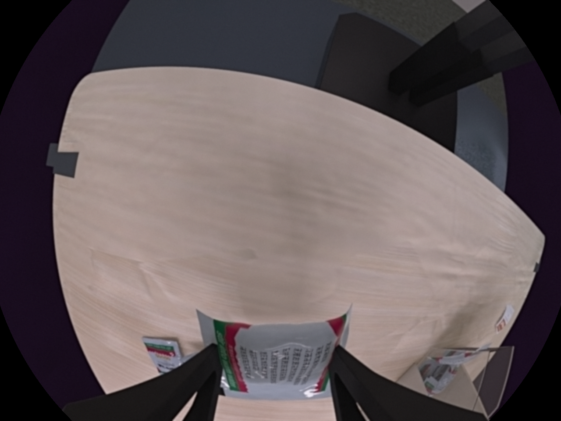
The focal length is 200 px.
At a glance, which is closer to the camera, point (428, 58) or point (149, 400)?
point (149, 400)

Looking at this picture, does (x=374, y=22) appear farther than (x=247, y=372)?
Yes

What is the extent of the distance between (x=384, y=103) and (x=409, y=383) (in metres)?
0.725

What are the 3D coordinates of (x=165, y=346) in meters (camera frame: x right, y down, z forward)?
(-0.102, 0.121, 0.133)

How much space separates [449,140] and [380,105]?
351 mm

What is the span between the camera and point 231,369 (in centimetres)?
7.4

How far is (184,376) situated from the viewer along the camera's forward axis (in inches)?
1.77

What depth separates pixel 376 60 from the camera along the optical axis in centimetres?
53.3

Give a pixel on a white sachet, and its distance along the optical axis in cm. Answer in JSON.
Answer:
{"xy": [299, 360], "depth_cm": 6.5}

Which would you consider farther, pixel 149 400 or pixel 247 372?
pixel 247 372

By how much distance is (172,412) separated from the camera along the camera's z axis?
0.031m

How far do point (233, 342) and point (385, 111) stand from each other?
725 millimetres

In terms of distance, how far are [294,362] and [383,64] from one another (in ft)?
2.731

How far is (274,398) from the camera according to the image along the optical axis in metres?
0.080

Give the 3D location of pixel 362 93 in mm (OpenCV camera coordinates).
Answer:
(266, -382, 552)

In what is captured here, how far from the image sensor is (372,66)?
0.536 m

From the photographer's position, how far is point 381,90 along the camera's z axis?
0.552 metres

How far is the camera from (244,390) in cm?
7.8
